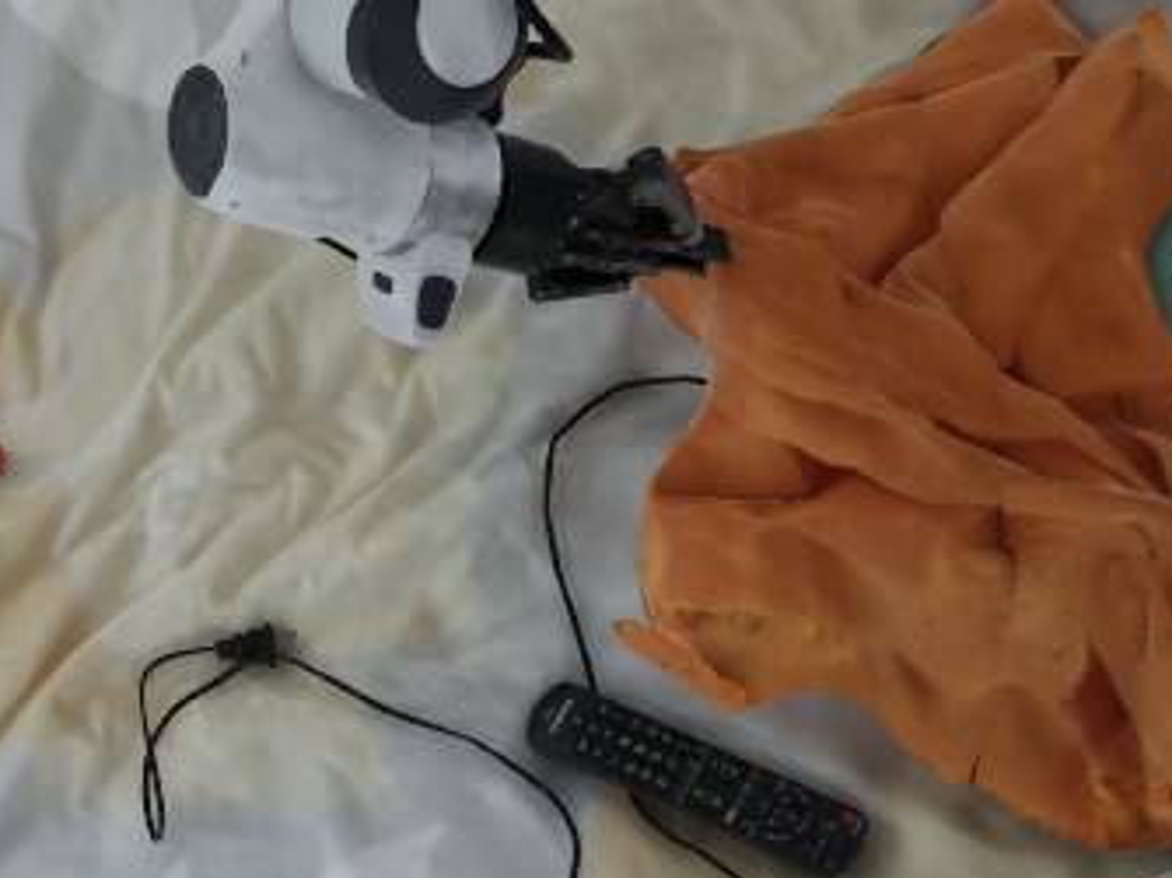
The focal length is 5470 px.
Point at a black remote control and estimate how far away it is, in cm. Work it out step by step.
Location: (813, 834)
Edge pixels: (532, 708), (856, 855)
Apparent size = √((856 - 532)² + (855 - 708)²) = 356 px
True size ≈ 21.4 cm
Depth = focal length × true size / apparent size = 5470 × 21.4 / 356 = 328.8 cm
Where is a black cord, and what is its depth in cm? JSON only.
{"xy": [257, 638], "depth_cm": 328.7}
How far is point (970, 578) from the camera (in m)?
3.148
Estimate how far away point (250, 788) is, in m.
3.255
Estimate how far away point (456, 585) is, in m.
3.304
